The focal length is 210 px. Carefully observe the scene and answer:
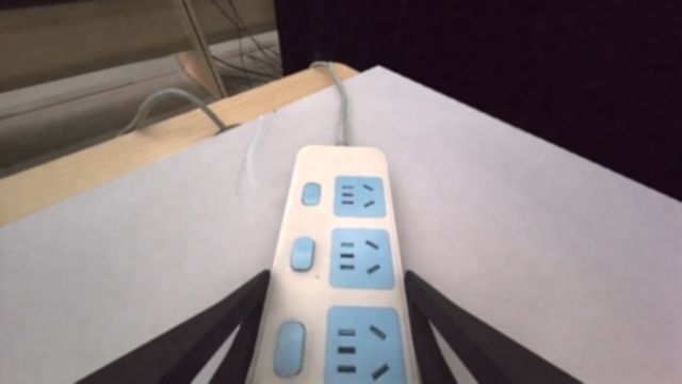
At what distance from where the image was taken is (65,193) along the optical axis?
202 millimetres

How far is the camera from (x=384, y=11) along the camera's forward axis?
3.277 feet

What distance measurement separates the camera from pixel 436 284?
0.141 metres

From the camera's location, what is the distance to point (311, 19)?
120.6 cm

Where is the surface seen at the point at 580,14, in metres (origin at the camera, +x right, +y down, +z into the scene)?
(0.708, -0.525, 0.621)

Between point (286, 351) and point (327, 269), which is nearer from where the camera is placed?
point (286, 351)

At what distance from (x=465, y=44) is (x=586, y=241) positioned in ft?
3.141

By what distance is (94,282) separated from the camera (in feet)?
0.434

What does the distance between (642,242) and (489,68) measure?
3.056ft

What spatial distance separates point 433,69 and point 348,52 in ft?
1.844

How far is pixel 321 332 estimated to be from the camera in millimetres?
96

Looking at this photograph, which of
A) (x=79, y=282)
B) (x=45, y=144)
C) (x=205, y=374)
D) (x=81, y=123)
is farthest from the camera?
(x=81, y=123)

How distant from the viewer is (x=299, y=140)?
222mm

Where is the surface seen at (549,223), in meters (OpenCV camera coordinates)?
(0.173, 0.026, 0.174)

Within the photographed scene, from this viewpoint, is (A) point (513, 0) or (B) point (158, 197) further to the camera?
(A) point (513, 0)

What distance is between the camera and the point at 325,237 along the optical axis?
0.124m

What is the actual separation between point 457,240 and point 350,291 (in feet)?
0.334
